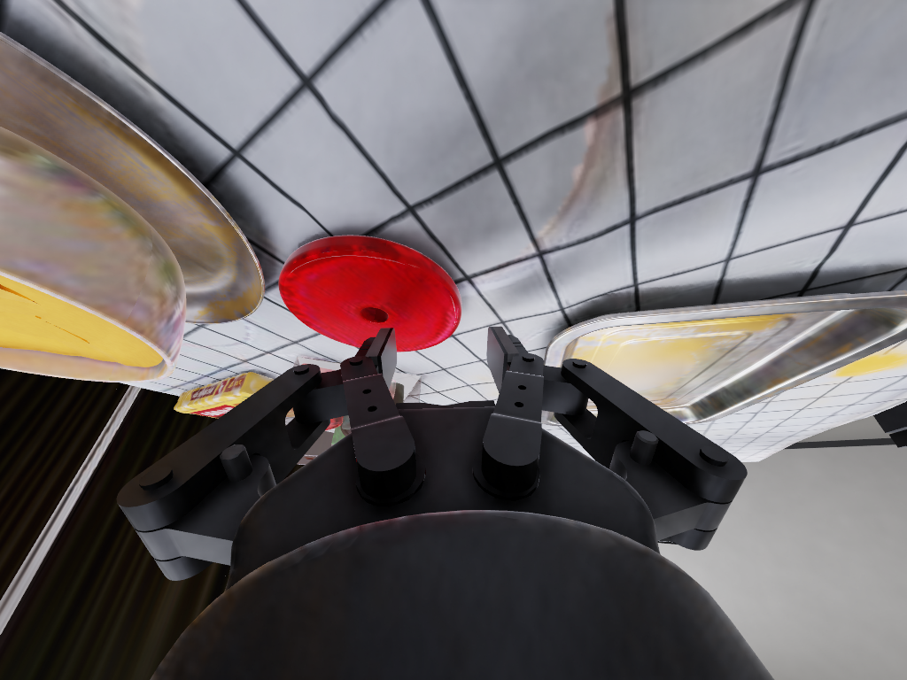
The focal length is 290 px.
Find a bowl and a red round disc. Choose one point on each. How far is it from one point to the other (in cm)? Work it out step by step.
Bowl: pixel (96, 266), depth ≈ 8.3 cm
Red round disc: pixel (371, 298), depth ≈ 14.8 cm
Offset across the image ≈ 6.1 cm
Depth offset = 14.8 − 8.3 = 6.5 cm
Total distance = √(offset across the image² + depth offset²) = √(6.1² + 6.5²) = 8.9 cm
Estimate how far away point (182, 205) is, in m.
0.115
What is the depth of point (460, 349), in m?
0.223
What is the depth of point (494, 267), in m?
0.144
